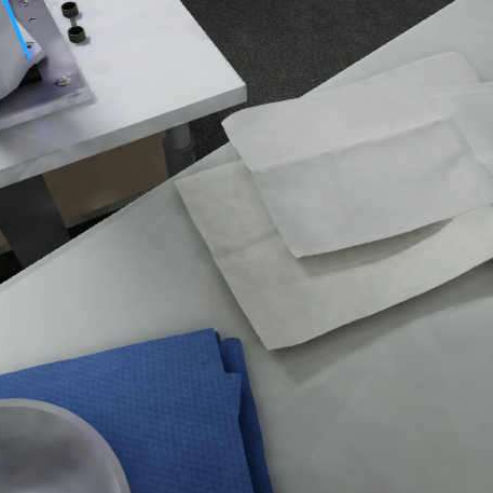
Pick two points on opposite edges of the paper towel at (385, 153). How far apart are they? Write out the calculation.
Actual span ≈ 15.1 cm
Opposite edges: (258, 189), (461, 132)
Span in pixels = √((461 - 258)² + (189 - 132)²) = 211 px
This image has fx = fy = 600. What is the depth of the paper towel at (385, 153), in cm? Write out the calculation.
Depth = focal length × actual span / span in pixels = 600 × 15.1 / 211 = 42.9 cm
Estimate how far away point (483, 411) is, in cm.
31.5
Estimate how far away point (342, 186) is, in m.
0.401
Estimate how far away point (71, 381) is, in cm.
33.8
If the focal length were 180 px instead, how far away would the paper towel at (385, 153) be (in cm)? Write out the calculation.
Depth = focal length × actual span / span in pixels = 180 × 15.1 / 211 = 12.9 cm
